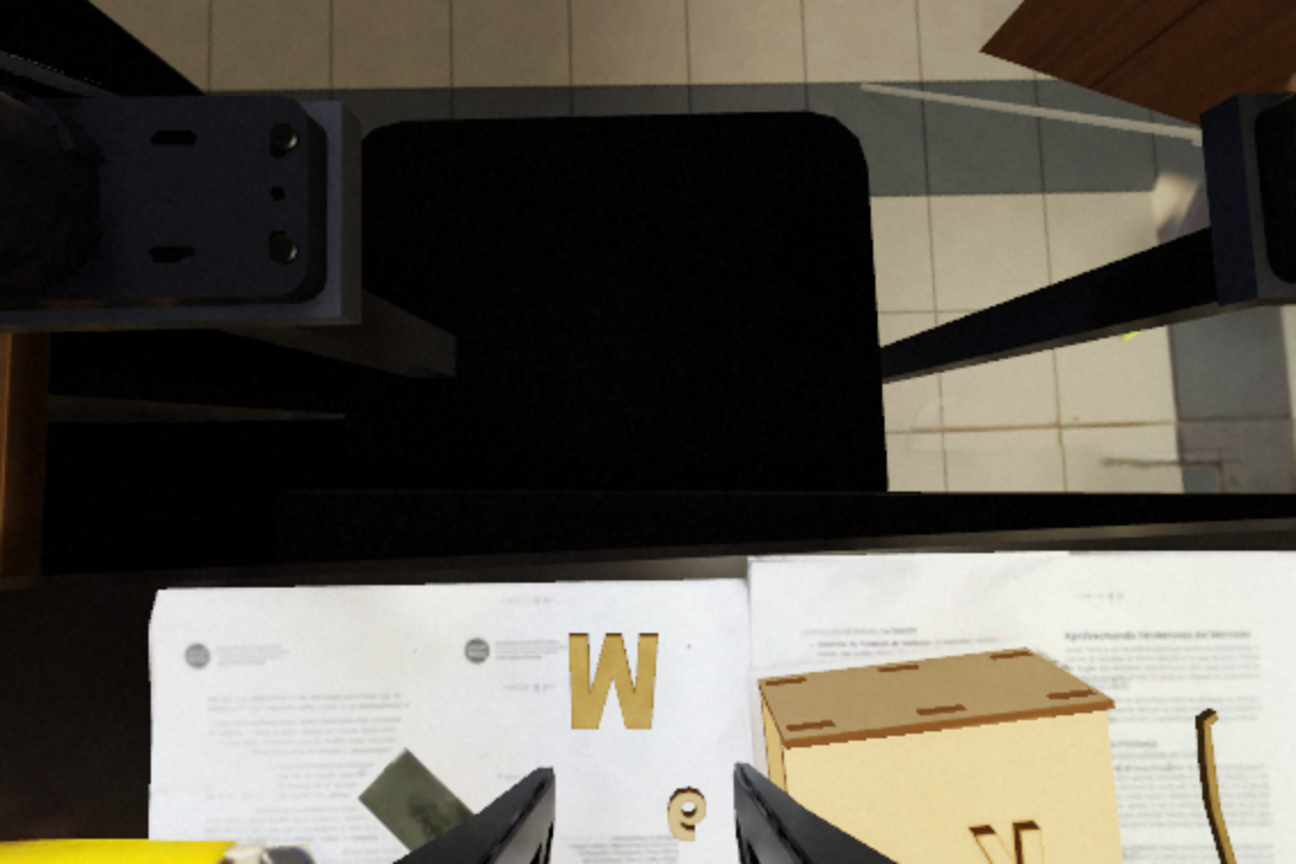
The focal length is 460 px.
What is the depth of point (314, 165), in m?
0.16
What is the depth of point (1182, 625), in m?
0.17
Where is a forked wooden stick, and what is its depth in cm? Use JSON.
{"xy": [1210, 785], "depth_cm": 16.4}
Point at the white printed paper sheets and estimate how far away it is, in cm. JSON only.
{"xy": [1173, 668], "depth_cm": 16.9}
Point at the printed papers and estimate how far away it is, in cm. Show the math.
Pixel: (373, 680)
Endpoints: (153, 723), (752, 723)
Size in pixels = 752 - 153 = 599 px
Physical size ≈ 21.0 cm
Depth = focal length · physical size / size in pixels = 460 · 21.0 / 599 = 16.1 cm
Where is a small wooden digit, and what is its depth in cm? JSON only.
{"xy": [686, 826], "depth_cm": 16.2}
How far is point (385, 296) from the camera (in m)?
0.48
